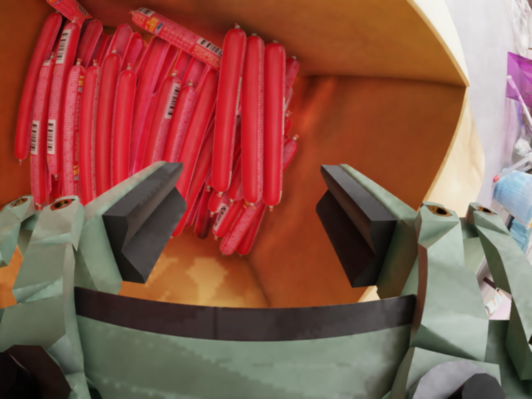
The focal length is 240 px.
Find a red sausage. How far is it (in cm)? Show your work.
Position in the image: (248, 173)
Endpoints: (241, 120), (263, 121)
Apparent span = √((263 - 241)² + (121 - 120)²) = 22 px
Physical span ≈ 1.7 cm
Depth = focal length · physical span / apparent span = 240 · 1.7 / 22 = 18.5 cm
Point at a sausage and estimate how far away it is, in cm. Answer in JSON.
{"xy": [38, 167], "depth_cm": 14.9}
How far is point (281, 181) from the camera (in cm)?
20.5
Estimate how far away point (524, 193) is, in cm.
61.4
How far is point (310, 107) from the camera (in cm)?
21.9
